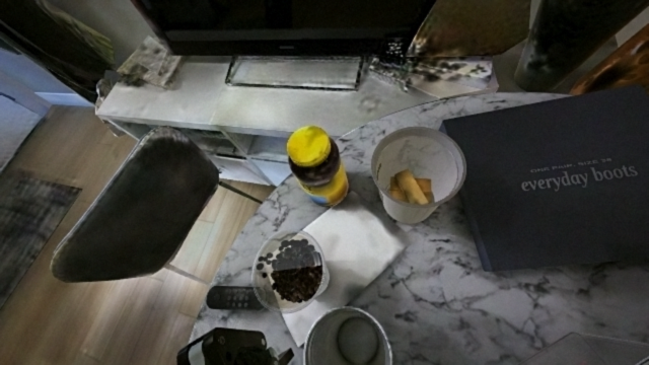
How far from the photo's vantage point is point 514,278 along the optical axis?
0.374 meters

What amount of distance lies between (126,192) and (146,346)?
1.011 m

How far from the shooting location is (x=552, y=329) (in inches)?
13.47

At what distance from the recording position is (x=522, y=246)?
35.9cm

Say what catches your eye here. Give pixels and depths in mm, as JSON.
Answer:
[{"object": "clear cup", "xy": [300, 259], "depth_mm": 325}, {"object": "translucent plastic container", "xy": [388, 157], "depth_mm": 396}, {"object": "chair", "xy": [145, 244], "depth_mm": 706}, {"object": "black remote", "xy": [224, 294], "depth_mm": 437}, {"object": "yellow-capped bottle", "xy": [330, 190], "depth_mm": 411}]

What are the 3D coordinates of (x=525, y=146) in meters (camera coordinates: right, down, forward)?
(0.326, -0.058, 0.414)

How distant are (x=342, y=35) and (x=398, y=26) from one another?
0.507ft

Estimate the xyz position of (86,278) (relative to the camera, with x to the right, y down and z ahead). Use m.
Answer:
(-0.568, 0.229, 0.609)

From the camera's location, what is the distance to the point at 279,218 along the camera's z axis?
0.491 m

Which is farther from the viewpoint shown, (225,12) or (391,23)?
(225,12)

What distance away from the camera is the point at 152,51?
1.012 metres

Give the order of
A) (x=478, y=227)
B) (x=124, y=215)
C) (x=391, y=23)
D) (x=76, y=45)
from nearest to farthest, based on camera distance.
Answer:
(x=478, y=227), (x=124, y=215), (x=391, y=23), (x=76, y=45)

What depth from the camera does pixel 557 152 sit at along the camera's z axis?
400mm

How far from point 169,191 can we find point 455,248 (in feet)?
2.313

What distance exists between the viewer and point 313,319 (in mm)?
402

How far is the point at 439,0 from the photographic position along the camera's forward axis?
21.46 inches

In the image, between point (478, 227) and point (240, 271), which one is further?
point (240, 271)

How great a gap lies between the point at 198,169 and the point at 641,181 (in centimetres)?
96.9
